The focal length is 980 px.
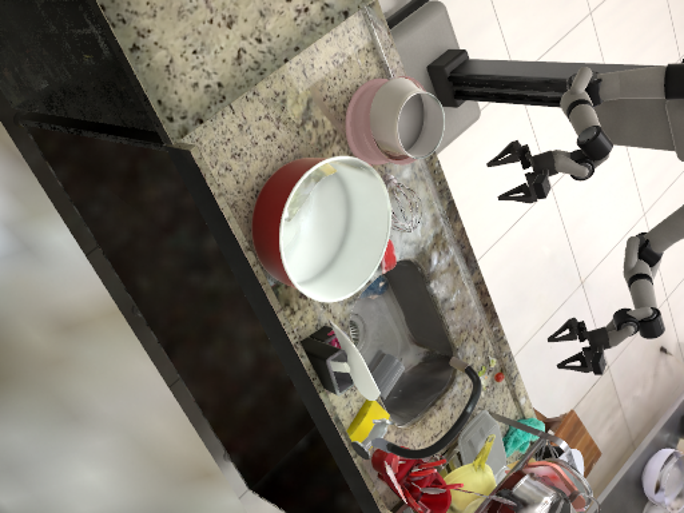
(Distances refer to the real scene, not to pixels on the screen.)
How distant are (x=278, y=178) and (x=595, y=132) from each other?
0.712 metres

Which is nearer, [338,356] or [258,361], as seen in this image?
[338,356]

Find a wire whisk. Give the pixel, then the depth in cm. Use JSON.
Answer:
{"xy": [388, 179], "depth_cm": 228.4}

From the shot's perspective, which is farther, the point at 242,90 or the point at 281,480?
the point at 281,480

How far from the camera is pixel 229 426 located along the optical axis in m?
3.063

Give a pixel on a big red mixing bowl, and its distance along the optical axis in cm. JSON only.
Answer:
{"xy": [294, 251], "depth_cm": 217.5}

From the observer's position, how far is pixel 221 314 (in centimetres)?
296.8

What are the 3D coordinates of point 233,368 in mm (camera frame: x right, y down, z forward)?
(-337, 345, 3033)

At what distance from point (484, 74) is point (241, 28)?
1355 mm

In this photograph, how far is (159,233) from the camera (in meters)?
2.779

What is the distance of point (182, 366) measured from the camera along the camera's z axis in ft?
9.547

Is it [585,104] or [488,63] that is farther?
[488,63]

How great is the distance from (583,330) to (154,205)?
1217 mm

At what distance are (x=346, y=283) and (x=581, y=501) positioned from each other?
921mm

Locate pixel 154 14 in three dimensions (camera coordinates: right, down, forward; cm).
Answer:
(-35.2, -45.4, 183.5)

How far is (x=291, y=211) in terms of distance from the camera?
6.989 feet

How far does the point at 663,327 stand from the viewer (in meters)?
2.452

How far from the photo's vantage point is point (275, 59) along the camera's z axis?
2031mm

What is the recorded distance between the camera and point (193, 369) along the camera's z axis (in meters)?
2.936

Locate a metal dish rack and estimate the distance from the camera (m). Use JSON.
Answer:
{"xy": [539, 442], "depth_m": 2.513}

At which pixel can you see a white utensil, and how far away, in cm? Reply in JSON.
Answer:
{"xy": [361, 370], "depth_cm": 213.2}

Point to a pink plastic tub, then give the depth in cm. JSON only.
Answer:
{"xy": [360, 131], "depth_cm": 218.5}
